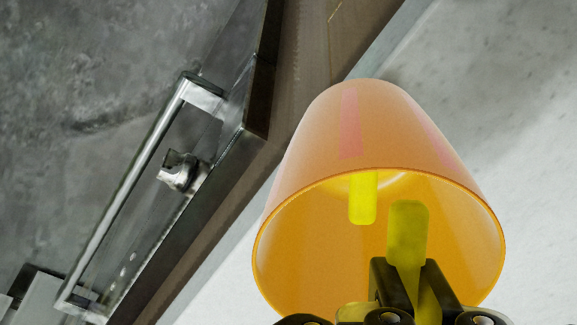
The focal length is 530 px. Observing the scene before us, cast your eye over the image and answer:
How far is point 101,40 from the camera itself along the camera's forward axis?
1.161 m

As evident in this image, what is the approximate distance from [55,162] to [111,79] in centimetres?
30.8

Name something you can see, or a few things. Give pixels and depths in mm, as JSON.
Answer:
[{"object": "shiny metal fixture", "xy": [172, 171], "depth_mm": 485}, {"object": "yellow fry", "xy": [412, 213], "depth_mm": 154}]

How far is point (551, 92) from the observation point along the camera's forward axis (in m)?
0.217

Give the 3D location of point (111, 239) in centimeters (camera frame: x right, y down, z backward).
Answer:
(-32.3, 14.0, -97.2)

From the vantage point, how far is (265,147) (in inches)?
15.74

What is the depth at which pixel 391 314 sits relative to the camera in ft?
0.403

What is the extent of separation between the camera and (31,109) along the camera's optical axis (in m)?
1.273

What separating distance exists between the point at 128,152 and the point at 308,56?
1015mm

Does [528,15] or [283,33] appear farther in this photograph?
[283,33]

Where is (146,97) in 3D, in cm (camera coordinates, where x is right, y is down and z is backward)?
(-33.1, -15.1, -124.2)

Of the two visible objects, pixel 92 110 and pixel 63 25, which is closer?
pixel 63 25

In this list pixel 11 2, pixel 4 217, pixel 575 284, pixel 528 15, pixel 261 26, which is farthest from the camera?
pixel 4 217

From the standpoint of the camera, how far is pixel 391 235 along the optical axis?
0.158 metres

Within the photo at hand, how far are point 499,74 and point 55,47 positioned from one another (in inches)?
45.35

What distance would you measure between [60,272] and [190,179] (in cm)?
132.0

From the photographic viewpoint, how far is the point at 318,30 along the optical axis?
1.388ft

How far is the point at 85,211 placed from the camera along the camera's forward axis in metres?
1.464
